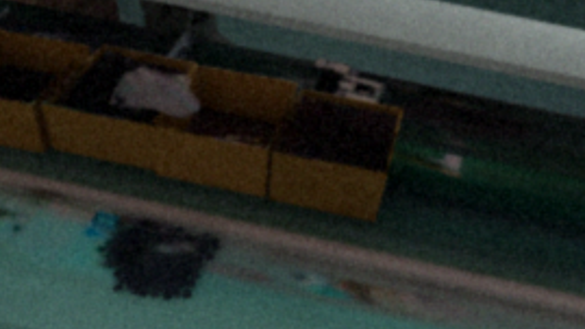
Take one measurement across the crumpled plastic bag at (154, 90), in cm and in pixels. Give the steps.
True size ≈ 20.9 cm
Opposite edges: (117, 83), (197, 99)
Size in the image = √((197 - 117)² + (99 - 83)²) = 82 px
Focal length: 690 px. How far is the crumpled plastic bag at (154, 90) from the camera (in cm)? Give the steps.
Depth = focal length · true size / size in the image = 690 · 20.9 / 82 = 175.9 cm
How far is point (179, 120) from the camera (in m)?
1.98
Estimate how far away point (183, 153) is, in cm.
184.3
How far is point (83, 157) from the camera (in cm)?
193.2
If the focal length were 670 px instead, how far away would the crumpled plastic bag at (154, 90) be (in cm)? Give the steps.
Depth = focal length · true size / size in the image = 670 · 20.9 / 82 = 170.8 cm
